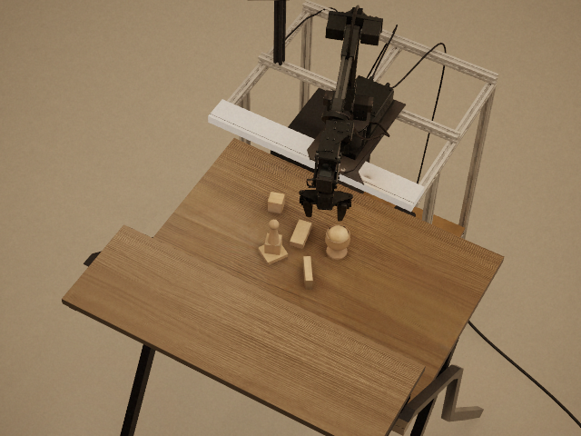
the rectangular wooden block @ (x=306, y=228) depth estimate:
254 centimetres
the wooden cube @ (x=278, y=206) minus the spot at pixel (x=326, y=394) depth:
41 centimetres
the wooden ball @ (x=335, y=232) depth from viewpoint:
247 centimetres
camera-to-wooden goblet @ (x=331, y=251) distance:
251 centimetres
